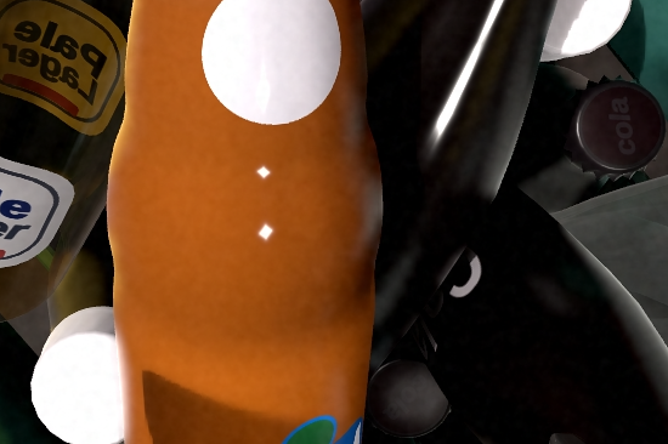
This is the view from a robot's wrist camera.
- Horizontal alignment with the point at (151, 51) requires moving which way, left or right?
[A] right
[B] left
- B
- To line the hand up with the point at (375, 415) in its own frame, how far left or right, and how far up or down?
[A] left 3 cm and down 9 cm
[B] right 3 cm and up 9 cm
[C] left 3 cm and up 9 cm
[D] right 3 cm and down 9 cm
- D
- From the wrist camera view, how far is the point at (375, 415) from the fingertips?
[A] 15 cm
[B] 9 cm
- A
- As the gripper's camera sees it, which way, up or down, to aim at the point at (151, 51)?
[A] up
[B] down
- A
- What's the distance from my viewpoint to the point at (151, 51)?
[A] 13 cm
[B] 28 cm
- A
